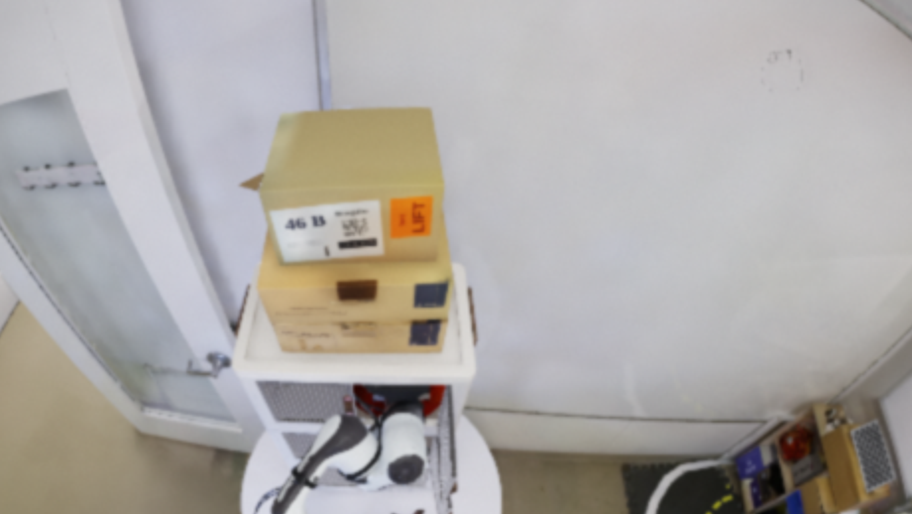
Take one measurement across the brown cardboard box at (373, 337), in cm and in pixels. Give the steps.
Actual size: about 31.6 cm
Opposite edges: (277, 341), (445, 335)
Size in the image = sqrt((445 - 277)^2 + (341 - 335)^2) = 168 px
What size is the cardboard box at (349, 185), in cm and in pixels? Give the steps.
Actual size: about 26.6 cm
Opposite edges: (251, 189), (443, 183)
Size in the image = sqrt((443 - 251)^2 + (189 - 183)^2) = 192 px
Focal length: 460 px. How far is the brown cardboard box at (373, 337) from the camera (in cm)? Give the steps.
Depth = focal length * actual size / size in the image = 460 * 31.6 / 168 = 86.5 cm
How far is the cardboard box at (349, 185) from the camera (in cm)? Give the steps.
Depth = focal length * actual size / size in the image = 460 * 26.6 / 192 = 63.7 cm
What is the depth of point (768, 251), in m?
1.008
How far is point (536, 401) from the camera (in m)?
1.798
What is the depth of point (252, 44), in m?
0.785
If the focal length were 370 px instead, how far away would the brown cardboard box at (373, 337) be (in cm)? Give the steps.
Depth = focal length * actual size / size in the image = 370 * 31.6 / 168 = 69.6 cm
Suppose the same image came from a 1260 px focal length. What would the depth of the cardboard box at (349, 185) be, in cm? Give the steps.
Depth = focal length * actual size / size in the image = 1260 * 26.6 / 192 = 174.6 cm
